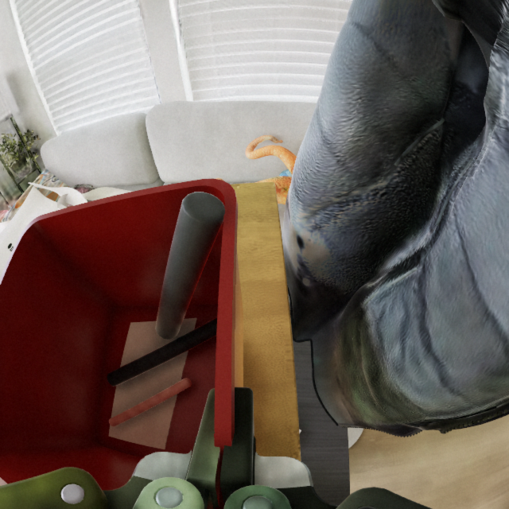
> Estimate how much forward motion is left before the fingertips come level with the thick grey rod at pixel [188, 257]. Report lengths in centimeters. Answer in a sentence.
The fingertips would draw level with the thick grey rod at pixel [188, 257] after a forward move of 2.3cm.
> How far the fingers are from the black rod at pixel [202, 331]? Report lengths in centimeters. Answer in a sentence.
From the fingertips, the distance to the black rod at pixel [202, 331] comes to 7.5cm.
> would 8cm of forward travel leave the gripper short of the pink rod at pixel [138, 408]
no
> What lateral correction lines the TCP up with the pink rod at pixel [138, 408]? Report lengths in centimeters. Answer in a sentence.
To line the gripper up with the pink rod at pixel [138, 408], it needs to move 6.3cm to the left.
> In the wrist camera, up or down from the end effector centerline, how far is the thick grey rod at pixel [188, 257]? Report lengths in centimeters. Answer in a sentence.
From the hand camera's perspective, the thick grey rod at pixel [188, 257] is offset from the gripper centerline by 4.9cm up.
